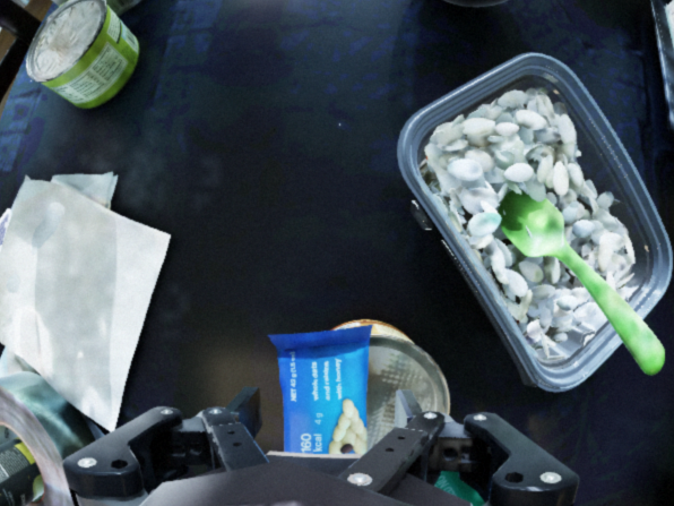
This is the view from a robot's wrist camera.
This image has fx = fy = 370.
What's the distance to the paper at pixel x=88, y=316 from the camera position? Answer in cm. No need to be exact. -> 23 cm
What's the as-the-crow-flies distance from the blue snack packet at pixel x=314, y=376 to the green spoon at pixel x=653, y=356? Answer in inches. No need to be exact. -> 8 in
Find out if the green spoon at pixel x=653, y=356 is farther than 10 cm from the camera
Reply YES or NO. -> YES
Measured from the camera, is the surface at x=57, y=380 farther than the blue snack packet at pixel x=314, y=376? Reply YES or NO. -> YES
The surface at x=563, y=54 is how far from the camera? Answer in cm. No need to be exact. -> 25 cm
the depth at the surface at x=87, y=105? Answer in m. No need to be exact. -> 0.25 m
